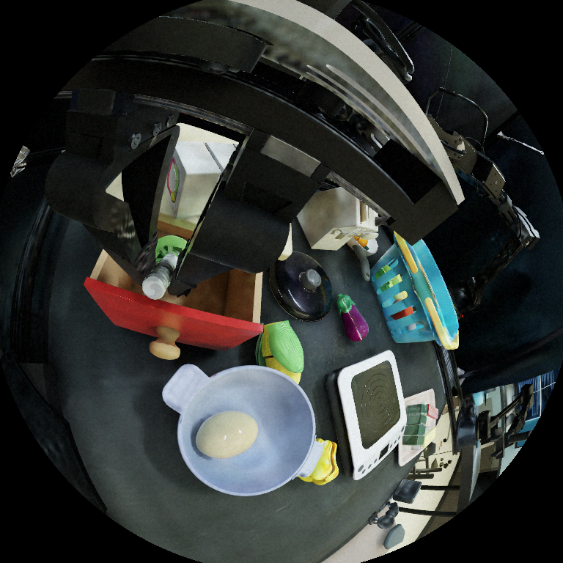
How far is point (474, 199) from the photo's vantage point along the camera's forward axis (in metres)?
0.456

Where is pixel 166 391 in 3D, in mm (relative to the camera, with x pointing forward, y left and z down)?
(112, 82, 78)

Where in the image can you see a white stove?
(369, 400)

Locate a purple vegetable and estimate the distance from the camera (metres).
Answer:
[349, 305], 0.298 metres

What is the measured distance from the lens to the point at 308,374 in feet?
0.782

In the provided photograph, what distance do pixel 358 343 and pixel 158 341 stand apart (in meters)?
0.297

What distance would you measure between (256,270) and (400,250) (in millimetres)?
350

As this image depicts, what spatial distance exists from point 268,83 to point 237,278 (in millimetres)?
328

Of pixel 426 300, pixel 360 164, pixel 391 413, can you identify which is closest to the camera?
pixel 360 164

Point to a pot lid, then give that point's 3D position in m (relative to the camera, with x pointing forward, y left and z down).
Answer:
(296,280), at (0.278, -0.021, -0.002)

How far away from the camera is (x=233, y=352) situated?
0.668ft

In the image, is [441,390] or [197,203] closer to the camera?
[197,203]

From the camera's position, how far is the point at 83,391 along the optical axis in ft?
0.329

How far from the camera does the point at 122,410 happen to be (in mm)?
116

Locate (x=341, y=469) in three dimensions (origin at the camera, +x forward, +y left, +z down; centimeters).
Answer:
(18.7, -8.4, 26.5)

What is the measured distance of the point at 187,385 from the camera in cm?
12.1

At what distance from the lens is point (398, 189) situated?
4.2cm

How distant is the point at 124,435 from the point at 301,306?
257 mm

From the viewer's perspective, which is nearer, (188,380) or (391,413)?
(188,380)

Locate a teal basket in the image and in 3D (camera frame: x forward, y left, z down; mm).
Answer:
[426,292], at (276, -242, 18)

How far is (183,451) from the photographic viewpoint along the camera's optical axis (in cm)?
9.4

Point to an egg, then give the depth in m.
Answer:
(237, 436), 0.124 m
